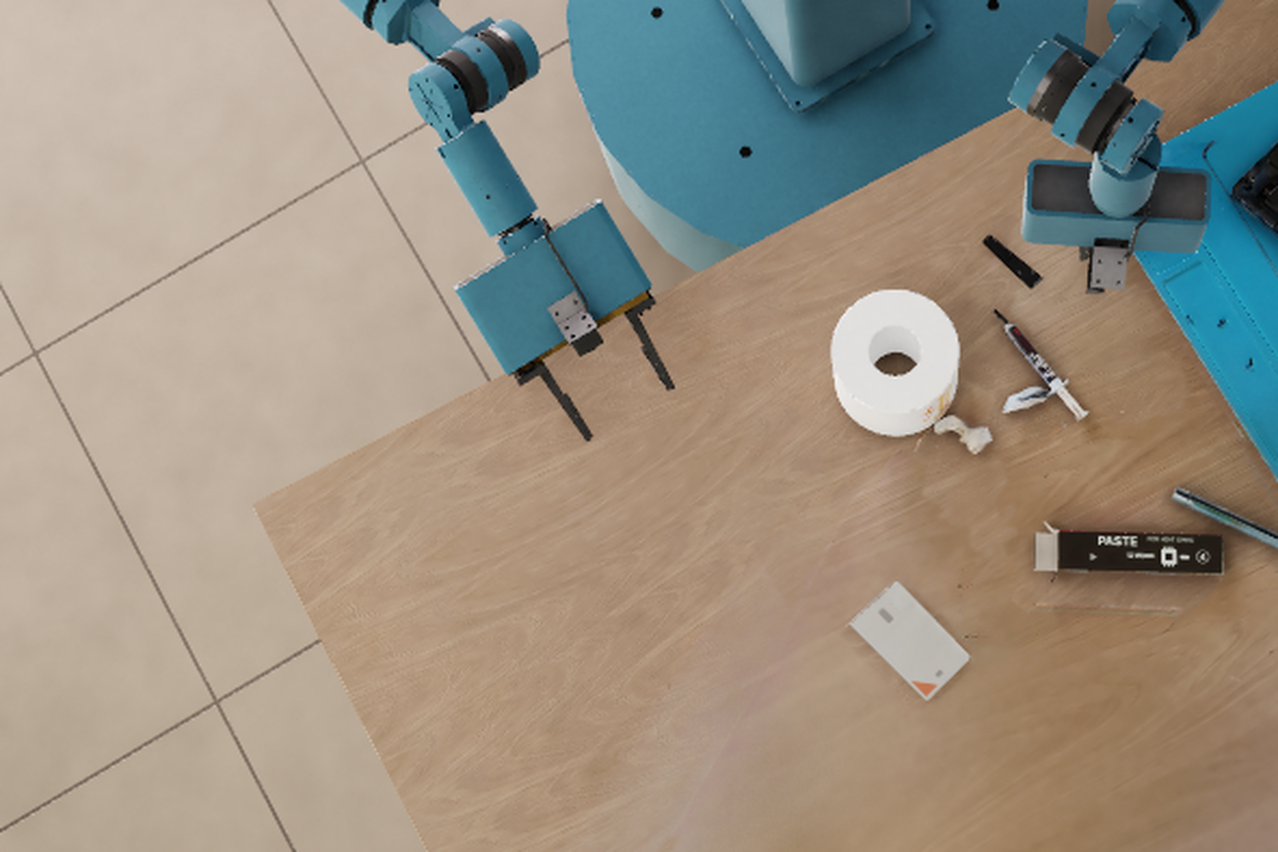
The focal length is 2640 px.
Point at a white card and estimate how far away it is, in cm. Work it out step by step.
Position in the image: (909, 634)
Edges: (873, 602), (950, 678)
Span in the image = sqrt((950 - 873)^2 + (678 - 602)^2) = 108 px
Actual span: about 8.8 cm
Distance from the camera = focal length * actual span / span in the image = 2640 * 8.8 / 108 = 215.1 cm
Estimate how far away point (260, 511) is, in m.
2.285
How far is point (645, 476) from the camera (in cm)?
225.5
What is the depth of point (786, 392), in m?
2.260
